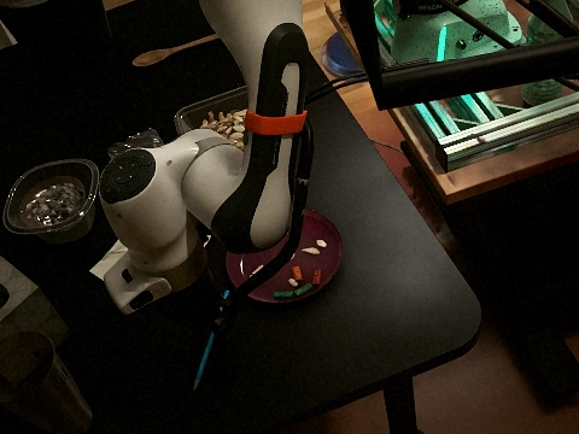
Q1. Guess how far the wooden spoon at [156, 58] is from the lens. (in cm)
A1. 151.8

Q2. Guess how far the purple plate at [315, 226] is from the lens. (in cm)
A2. 112.0

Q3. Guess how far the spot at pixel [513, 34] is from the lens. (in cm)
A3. 119.3

